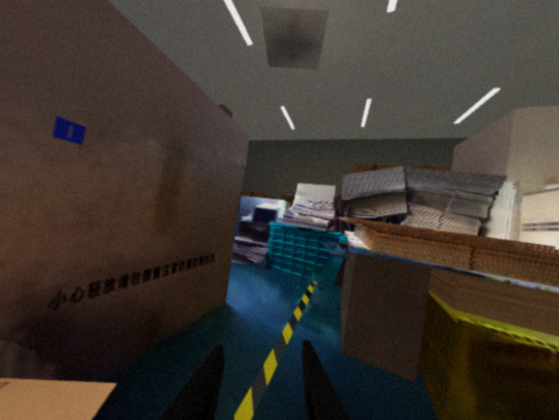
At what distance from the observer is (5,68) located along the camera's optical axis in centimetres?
25.9

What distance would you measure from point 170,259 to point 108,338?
0.234m

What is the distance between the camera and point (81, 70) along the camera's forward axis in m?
0.328

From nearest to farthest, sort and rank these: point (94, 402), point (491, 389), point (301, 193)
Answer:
1. point (94, 402)
2. point (491, 389)
3. point (301, 193)

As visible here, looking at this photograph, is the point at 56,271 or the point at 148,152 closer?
the point at 56,271

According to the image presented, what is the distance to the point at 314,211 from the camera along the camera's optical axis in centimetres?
139.9

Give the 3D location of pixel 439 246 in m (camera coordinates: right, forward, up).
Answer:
(0.380, 0.402, -0.086)

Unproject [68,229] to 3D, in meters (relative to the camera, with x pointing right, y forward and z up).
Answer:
(-0.454, 0.358, -0.041)

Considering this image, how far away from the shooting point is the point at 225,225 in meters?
0.808

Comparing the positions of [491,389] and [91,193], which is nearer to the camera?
[91,193]

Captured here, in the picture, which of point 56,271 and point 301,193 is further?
point 301,193

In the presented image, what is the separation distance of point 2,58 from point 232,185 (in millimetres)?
605

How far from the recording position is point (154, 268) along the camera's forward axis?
1.776 feet

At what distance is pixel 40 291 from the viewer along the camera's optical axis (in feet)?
1.113

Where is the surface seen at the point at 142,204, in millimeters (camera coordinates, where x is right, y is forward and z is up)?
(-398, 481, 16)

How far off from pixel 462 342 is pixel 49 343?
3.247 ft

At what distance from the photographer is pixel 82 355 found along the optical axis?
0.413 metres

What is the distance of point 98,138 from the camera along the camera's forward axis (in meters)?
0.371

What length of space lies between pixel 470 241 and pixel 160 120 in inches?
33.40

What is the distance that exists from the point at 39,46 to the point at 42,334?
55.4 cm

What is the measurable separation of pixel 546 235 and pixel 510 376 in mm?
785

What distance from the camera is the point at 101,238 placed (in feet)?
1.351

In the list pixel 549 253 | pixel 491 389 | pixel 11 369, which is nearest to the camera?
pixel 11 369
